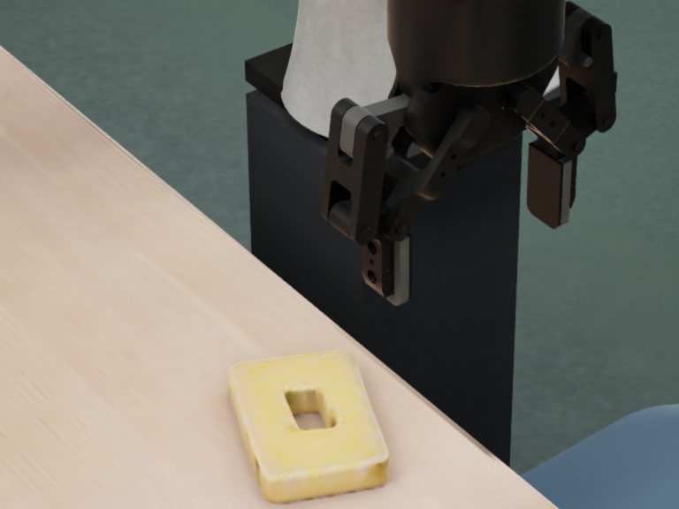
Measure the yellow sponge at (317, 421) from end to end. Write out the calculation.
Actual size ≈ 7.9 cm
Edges: (244, 444), (371, 405)
Size in the image = √((371 - 244)² + (444 - 405)²) = 133 px
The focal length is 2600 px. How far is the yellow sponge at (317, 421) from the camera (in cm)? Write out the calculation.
Distance = focal length · actual size / size in the image = 2600 · 7.9 / 133 = 154.4 cm
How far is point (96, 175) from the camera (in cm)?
176.3
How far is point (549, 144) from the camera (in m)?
1.17
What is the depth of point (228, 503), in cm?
148.7
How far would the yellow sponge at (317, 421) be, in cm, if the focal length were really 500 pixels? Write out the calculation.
Distance = focal length · actual size / size in the image = 500 · 7.9 / 133 = 29.7 cm
